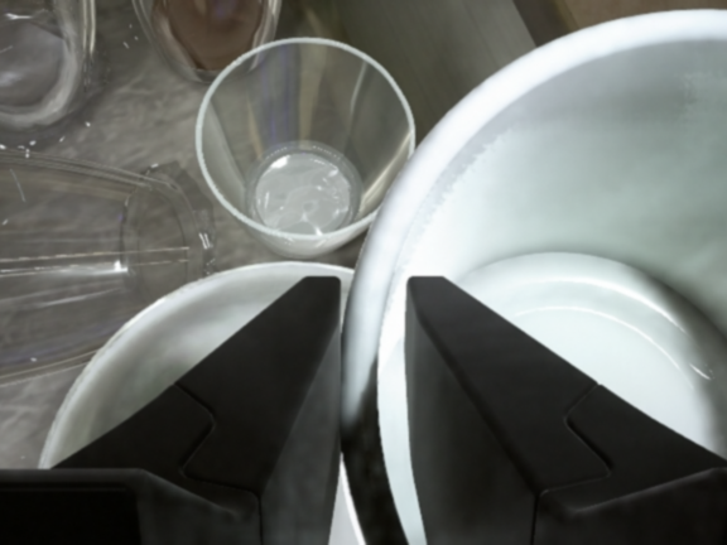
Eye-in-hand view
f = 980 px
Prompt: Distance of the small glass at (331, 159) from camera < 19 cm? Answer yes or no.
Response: No.

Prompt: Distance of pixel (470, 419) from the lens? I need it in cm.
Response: Pixel (470, 419) sits about 7.6 cm away.

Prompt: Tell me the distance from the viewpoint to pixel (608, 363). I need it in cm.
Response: I'd say 17.0 cm.

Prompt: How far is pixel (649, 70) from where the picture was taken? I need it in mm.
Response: I'd estimate 119 mm.

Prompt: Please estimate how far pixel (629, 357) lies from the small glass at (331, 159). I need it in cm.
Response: They're about 24.9 cm apart.

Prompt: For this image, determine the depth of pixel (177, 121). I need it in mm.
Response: Approximately 418 mm.

